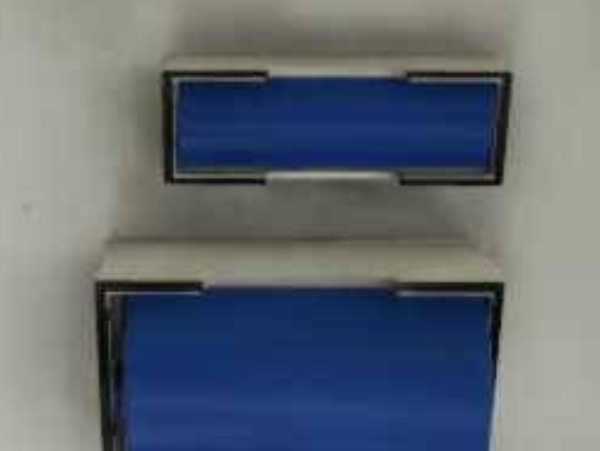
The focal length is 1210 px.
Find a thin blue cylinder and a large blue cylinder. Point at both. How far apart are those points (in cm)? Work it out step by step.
Thin blue cylinder: at (292, 133), depth ≈ 19.0 cm
Large blue cylinder: at (271, 370), depth ≈ 18.9 cm
Gap in the image plane ≈ 3.7 cm
Depth gap = 19.0 − 18.9 = 0.1 cm
Straight-line distance = √(gap in the image plane² + depth gap²) = √(3.7² + 0.1²) = 3.7 cm
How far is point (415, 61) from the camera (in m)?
0.195
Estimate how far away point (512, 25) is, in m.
0.198
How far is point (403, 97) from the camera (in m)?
0.190
